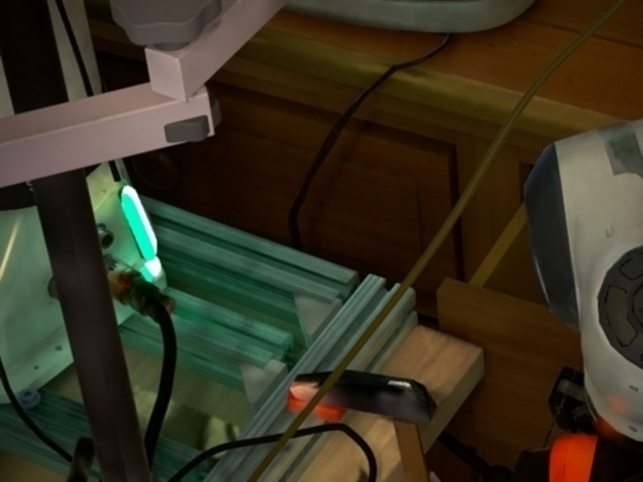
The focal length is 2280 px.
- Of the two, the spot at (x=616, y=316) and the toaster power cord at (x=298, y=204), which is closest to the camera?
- the spot at (x=616, y=316)
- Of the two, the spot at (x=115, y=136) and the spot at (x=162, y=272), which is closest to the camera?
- the spot at (x=115, y=136)
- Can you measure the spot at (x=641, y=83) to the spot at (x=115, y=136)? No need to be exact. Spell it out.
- two feet
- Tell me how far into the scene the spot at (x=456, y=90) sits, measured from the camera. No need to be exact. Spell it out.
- five feet
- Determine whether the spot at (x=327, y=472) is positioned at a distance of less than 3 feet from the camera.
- no
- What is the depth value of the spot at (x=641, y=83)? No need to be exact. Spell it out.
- five feet
